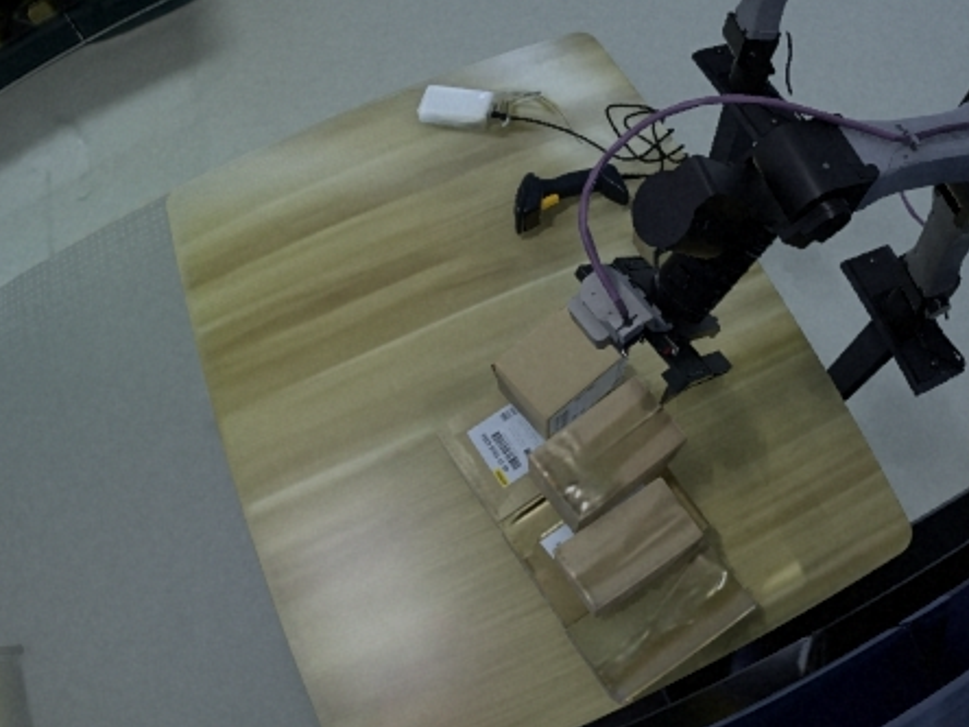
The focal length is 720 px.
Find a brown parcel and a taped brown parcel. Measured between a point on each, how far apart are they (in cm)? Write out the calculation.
Brown parcel: pixel (498, 474), depth ~ 78.5 cm
Taped brown parcel: pixel (662, 612), depth ~ 71.7 cm
Difference in the image plane ~ 22.2 cm
Depth difference = 78.5 - 71.7 = 6.8 cm
Total distance = sqrt(difference in the image plane**2 + depth difference**2) = sqrt(22.2**2 + 6.8**2) = 23.2 cm
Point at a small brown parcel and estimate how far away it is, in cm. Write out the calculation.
Location: (633, 549)
Opposite edges: (572, 586), (685, 507)
Size in pixels = sqrt((685 - 572)**2 + (586 - 507)**2) = 138 px
Physical size ~ 13.9 cm
Depth = focal length * physical size / size in pixels = 720 * 13.9 / 138 = 72.5 cm
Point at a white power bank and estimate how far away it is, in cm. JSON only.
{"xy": [457, 110], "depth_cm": 106.0}
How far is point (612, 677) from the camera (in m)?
0.694
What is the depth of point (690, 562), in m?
0.736
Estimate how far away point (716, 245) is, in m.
0.496
